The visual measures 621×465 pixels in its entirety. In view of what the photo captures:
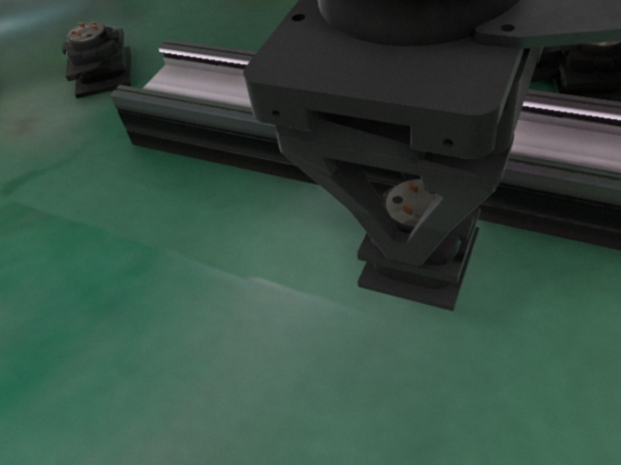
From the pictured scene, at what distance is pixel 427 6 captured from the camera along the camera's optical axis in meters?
0.144

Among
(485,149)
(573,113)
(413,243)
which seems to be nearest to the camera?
(485,149)

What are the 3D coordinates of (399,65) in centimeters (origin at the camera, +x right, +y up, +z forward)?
(2.2, 4.1, 14.8)

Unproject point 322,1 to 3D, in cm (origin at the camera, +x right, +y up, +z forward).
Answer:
(0.3, 6.3, 16.4)

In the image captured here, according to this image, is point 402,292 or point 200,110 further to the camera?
point 200,110

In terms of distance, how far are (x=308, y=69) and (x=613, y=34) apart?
73 millimetres

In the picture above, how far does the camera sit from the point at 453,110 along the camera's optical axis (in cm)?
13.4

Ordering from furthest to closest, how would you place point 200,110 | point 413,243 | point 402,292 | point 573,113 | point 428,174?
point 200,110 → point 573,113 → point 402,292 → point 413,243 → point 428,174

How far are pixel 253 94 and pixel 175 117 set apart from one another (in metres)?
0.218

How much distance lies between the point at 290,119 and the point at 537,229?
0.195m

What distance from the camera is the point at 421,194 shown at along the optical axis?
237mm

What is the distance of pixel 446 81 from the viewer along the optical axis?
14.2 cm

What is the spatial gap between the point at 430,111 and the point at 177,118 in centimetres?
25.1

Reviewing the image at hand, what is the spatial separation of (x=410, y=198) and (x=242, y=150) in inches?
5.83

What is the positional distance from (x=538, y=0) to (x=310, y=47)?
0.195ft

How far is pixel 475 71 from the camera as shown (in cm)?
14.3

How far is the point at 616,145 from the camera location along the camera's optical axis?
30.6 centimetres

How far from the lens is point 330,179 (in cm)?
19.4

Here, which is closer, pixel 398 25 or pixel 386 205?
pixel 398 25

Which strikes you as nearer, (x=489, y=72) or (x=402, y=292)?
(x=489, y=72)

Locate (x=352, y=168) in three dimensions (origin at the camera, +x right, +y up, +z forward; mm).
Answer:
(14, 21, 202)

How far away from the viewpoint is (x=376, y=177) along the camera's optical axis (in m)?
0.327

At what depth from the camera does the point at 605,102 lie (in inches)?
12.10
